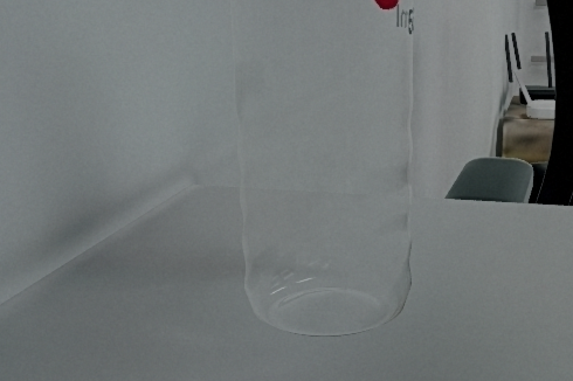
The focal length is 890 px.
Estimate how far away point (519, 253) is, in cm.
41.9
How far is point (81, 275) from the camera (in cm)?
38.7
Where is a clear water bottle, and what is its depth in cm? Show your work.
Pixel: (350, 206)
Opposite edges: (236, 113), (411, 113)
Span in the image = 411 − 236 = 175 px
Real span ≈ 6.1 cm
Distance = focal length × real span / span in the image = 890 × 6.1 / 175 = 31.0 cm
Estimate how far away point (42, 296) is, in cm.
36.4
